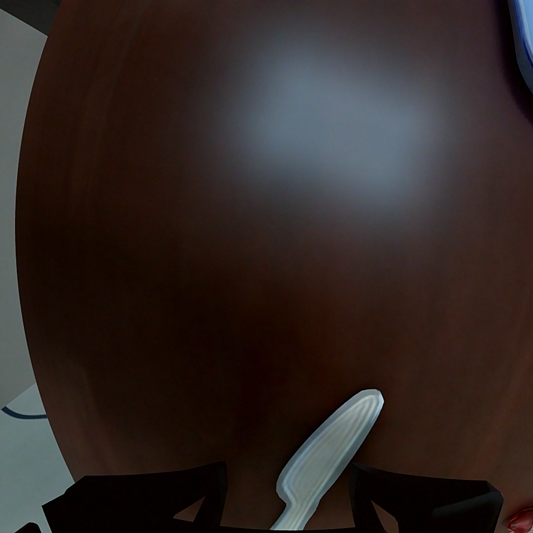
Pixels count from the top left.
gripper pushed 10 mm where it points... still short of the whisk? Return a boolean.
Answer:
True
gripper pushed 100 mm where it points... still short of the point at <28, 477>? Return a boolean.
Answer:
False
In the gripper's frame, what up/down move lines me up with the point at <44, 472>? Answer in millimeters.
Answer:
down 100
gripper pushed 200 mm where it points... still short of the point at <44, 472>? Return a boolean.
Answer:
False
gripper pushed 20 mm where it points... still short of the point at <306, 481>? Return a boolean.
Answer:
False
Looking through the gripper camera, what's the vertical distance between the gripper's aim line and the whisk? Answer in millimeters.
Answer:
down 103
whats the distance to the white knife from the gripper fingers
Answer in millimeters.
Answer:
17
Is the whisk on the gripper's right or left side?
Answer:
right
